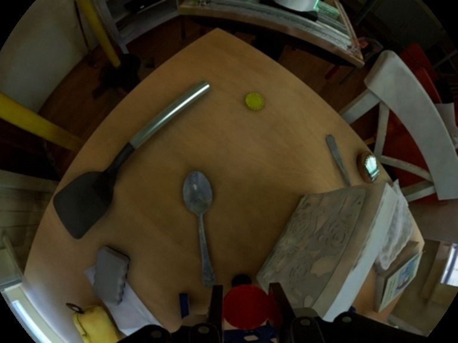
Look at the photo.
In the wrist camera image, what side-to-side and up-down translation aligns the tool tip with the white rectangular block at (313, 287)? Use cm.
right 6.7 cm, down 2.6 cm
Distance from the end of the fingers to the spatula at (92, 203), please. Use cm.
about 26.2 cm
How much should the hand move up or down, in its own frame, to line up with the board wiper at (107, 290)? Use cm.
down 11.3 cm
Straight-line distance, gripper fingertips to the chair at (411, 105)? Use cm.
about 43.8 cm
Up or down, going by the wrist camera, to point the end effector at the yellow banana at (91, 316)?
down
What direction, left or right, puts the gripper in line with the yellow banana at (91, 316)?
left
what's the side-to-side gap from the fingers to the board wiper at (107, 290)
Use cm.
left 21.3 cm
